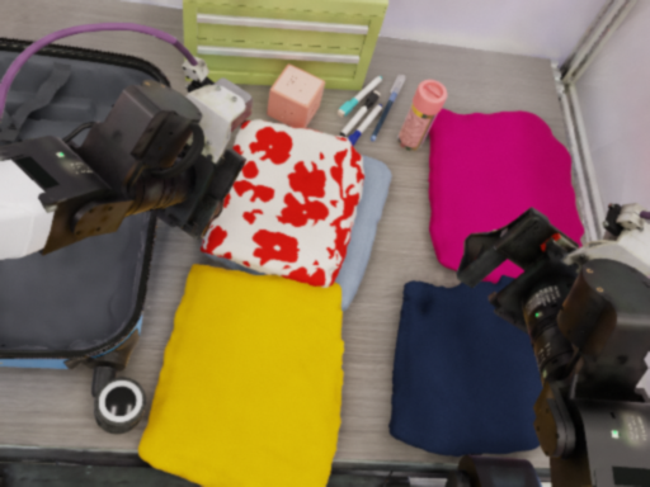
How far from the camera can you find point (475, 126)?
1012 mm

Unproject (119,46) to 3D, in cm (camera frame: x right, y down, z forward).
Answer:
(-32.1, -30.9, 100.7)

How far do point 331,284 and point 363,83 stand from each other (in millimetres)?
386

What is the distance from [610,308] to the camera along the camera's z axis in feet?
1.522

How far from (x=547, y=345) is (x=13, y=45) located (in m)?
0.745

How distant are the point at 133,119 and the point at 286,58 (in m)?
0.492

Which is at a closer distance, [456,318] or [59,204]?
[59,204]

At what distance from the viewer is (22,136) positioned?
880 mm

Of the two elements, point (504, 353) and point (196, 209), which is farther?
point (504, 353)

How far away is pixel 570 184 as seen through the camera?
994 mm

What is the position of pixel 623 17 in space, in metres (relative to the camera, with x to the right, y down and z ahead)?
(0.491, -0.372, 1.058)

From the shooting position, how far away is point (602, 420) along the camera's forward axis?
1.510ft

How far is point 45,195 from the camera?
1.508 feet

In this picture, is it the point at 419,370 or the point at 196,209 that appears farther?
the point at 419,370

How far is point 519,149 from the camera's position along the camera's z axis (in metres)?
1.004

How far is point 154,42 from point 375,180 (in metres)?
0.421

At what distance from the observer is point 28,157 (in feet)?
1.576
